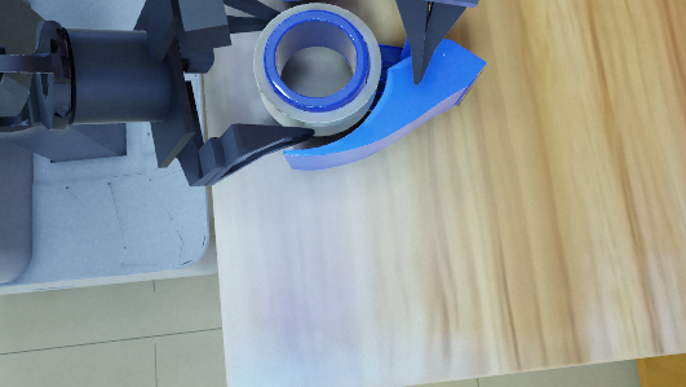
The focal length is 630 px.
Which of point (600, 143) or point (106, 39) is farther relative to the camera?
point (600, 143)

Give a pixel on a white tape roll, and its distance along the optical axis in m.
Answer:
[330,123], 0.440 m

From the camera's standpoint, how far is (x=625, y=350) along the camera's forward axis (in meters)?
0.444

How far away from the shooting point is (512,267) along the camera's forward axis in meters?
0.457

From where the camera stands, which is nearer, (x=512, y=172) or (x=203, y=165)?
(x=203, y=165)

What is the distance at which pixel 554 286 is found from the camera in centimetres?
45.4

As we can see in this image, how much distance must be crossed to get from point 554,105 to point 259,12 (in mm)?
233

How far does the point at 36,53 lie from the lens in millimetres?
335

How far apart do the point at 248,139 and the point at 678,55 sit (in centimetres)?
34.1

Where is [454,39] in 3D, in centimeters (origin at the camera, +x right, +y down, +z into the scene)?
(8.7, -12.1, 48.9)

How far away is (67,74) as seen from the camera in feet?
1.136

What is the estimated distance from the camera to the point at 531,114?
18.74 inches

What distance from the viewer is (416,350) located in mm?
451

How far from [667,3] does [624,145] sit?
123mm

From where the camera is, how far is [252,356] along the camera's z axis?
455 mm

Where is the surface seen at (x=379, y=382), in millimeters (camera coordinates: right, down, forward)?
(26, 135, 448)

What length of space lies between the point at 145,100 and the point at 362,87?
150 mm
